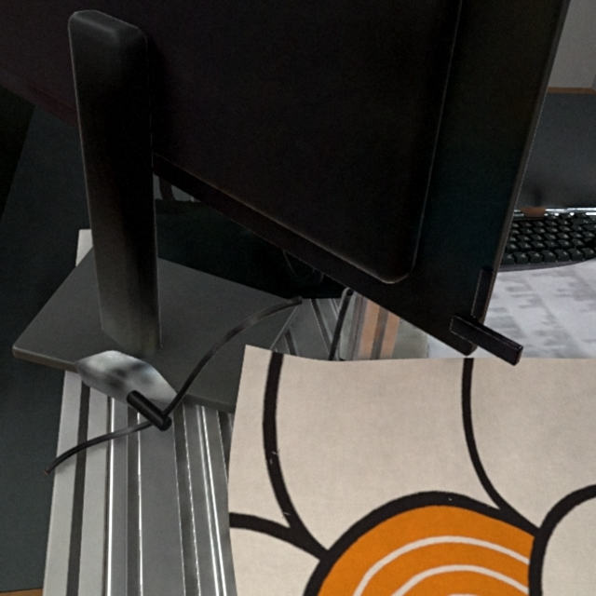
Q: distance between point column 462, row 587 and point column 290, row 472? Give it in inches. 6.0
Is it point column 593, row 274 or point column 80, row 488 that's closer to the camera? point column 80, row 488
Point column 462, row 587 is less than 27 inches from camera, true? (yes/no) yes
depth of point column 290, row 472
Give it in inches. 22.2
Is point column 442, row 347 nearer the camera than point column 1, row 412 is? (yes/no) yes
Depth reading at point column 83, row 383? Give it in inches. 26.9
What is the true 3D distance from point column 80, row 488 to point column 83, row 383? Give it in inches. 5.0
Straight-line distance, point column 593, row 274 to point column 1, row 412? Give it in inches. 51.1
